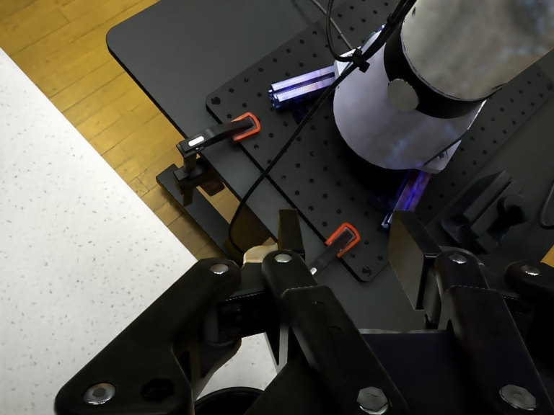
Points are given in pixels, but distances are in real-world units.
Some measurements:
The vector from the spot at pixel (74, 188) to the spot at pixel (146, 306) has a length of 5.2 inches.
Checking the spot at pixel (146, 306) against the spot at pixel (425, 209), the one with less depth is the spot at pixel (146, 306).
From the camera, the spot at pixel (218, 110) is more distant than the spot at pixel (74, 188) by 4.9 inches.
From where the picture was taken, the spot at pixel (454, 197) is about 23.4 inches away.
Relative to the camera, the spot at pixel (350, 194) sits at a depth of 21.5 inches.
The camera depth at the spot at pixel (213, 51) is 22.5 inches.
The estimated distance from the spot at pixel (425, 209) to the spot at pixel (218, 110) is 11.5 inches.
